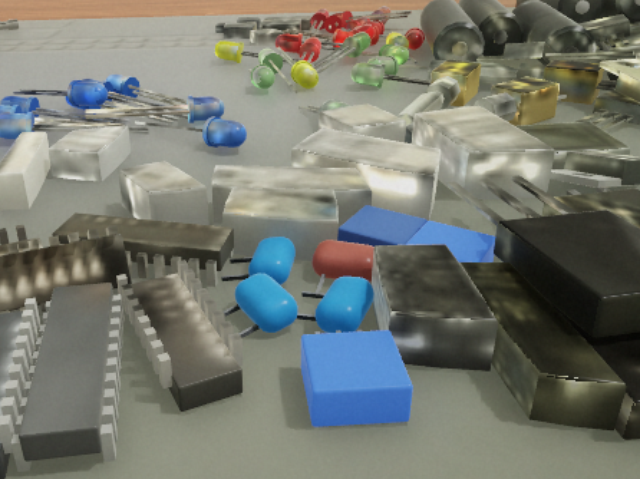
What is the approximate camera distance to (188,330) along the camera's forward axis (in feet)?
0.250

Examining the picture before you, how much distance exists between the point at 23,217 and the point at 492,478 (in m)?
0.083

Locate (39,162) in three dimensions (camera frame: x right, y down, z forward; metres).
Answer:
(-0.052, -0.014, 0.119)

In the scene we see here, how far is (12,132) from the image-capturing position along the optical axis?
13.7cm

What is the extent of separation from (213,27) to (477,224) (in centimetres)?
17.9

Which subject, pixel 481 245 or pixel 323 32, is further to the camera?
pixel 323 32

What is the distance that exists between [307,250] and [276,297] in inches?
0.68

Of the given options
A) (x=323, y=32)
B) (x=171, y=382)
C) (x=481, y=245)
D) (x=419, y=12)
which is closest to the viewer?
(x=171, y=382)

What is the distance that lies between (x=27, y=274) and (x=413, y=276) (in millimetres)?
49

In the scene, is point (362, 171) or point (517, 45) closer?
point (362, 171)

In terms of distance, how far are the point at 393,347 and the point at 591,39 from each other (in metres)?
0.143

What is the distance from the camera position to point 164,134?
146 millimetres

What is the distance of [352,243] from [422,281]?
0.016m

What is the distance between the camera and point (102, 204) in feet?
0.372

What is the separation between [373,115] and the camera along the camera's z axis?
0.447 feet

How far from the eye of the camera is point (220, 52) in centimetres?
20.1

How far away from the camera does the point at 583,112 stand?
16.2 centimetres

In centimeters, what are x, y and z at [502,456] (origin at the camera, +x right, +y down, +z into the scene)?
(1.7, 2.1, 6.6)

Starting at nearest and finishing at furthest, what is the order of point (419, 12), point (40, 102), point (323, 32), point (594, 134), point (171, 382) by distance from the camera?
1. point (171, 382)
2. point (594, 134)
3. point (40, 102)
4. point (323, 32)
5. point (419, 12)

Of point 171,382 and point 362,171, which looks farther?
point 362,171

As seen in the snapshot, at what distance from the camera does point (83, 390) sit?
6.4 cm

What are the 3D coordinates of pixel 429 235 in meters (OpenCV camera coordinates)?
(0.015, -0.001, 0.095)

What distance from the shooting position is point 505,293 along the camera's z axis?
0.081 metres
